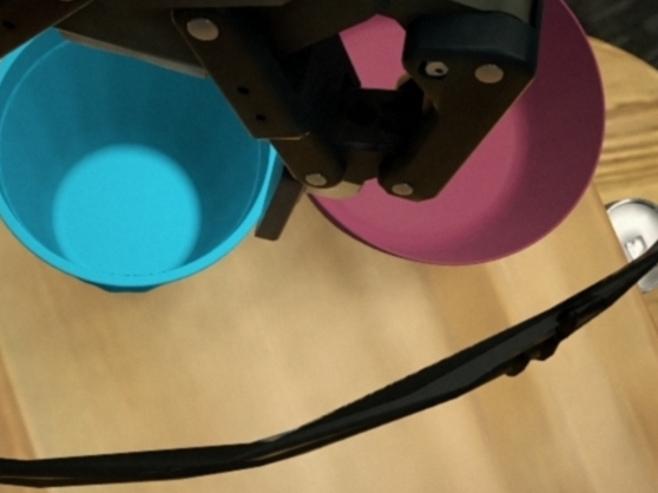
Input: What's the z-distance of pixel [309, 461] from the camera?
Output: Approximately 37.8 centimetres
Input: Give me the depth of pixel [420, 421].
Output: Approximately 38.8 centimetres
Input: I wonder if pixel [618, 310] is further away from the camera than pixel [321, 156].
Output: Yes
Input: what is distance of pixel [237, 380] to the camera
Output: Approximately 37.8 centimetres
Input: Report the depth value at pixel [175, 396].
Output: Approximately 37.2 centimetres
